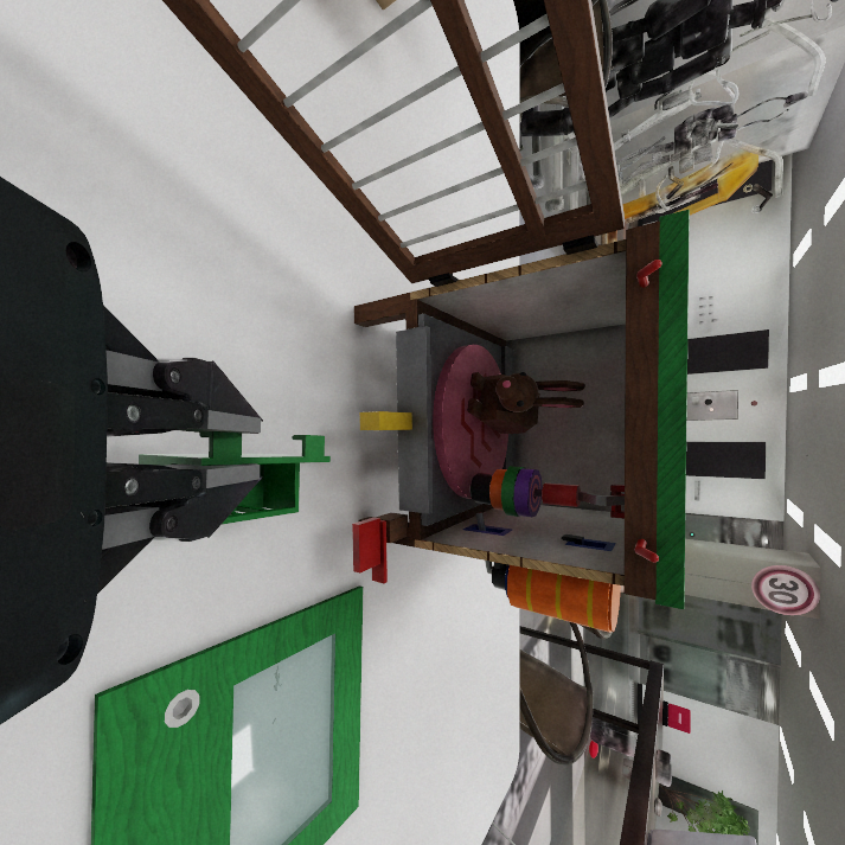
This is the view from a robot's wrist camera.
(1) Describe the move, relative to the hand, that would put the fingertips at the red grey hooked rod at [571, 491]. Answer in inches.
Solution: 6.8 right / 1.2 down / 4.5 forward
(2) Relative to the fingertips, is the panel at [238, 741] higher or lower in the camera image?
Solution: Lower
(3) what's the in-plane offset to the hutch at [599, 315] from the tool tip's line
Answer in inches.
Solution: 8.5 right / 4.3 up
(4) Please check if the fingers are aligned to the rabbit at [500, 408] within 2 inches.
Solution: Nope
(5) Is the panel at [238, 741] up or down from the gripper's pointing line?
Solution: down
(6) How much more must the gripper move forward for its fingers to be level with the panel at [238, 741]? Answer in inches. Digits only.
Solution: 2.7
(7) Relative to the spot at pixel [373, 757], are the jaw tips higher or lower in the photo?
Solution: Higher
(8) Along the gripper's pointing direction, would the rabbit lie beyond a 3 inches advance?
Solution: Yep
